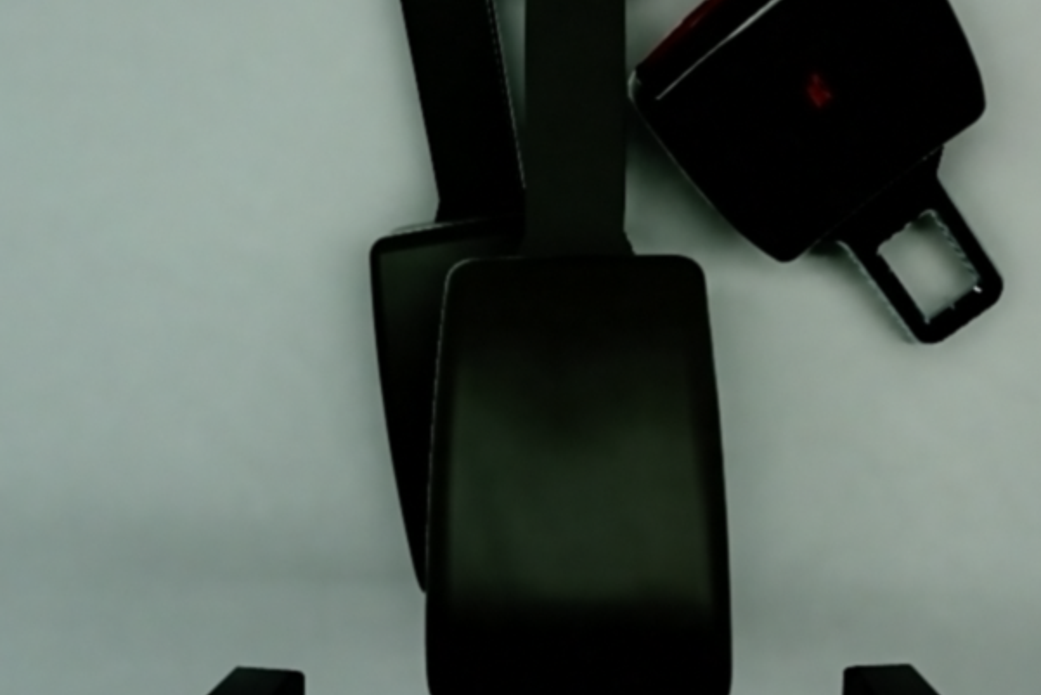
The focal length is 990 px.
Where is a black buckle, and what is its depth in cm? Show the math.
Position in the image: (808, 155)
Opposite edges: (739, 232), (974, 55)
Apparent span = sqrt((974 - 739)^2 + (232 - 55)^2) = 294 px
Actual span ≈ 4.9 cm
Distance from the camera = focal length * actual span / apparent span = 990 * 4.9 / 294 = 16.5 cm
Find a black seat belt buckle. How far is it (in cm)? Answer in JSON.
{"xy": [615, 588], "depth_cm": 15.7}
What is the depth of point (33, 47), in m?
0.20
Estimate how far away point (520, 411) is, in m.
0.16
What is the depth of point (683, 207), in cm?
20.7
